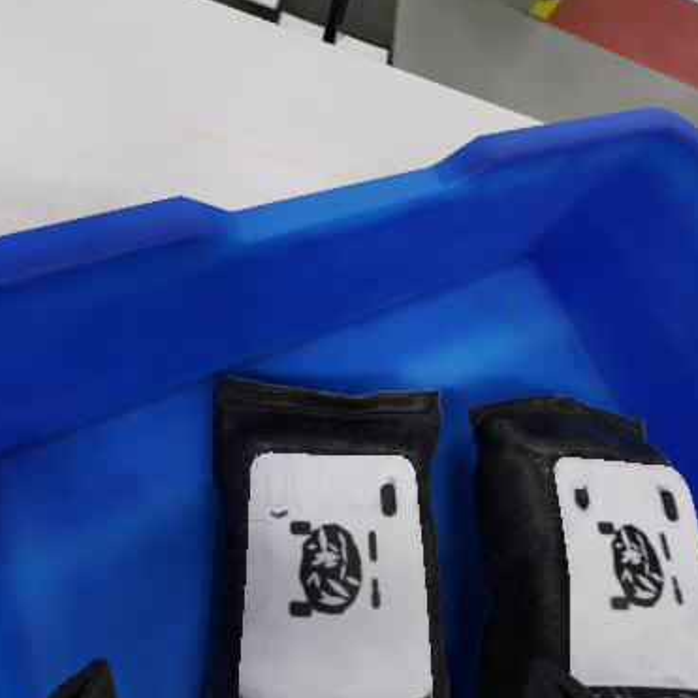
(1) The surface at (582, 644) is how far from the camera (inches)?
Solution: approximately 4.7 in
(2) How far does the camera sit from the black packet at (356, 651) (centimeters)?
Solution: approximately 11.0 cm
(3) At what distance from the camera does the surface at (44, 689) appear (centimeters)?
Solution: approximately 10.8 cm
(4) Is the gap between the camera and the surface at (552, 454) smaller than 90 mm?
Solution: no
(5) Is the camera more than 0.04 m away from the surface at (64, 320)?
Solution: yes
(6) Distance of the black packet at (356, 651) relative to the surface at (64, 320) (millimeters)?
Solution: approximately 118 mm
